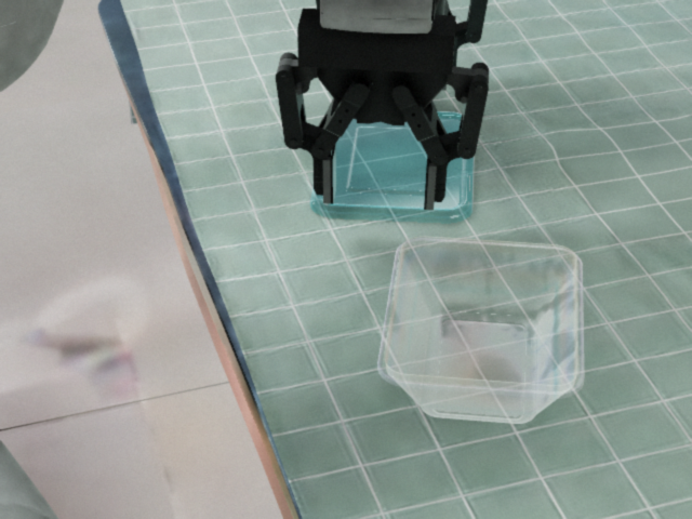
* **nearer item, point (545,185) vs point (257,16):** point (545,185)
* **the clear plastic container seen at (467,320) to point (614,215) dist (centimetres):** 16.7
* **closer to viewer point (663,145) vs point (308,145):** point (308,145)
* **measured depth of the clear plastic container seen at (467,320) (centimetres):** 92.6
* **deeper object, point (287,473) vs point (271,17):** point (271,17)
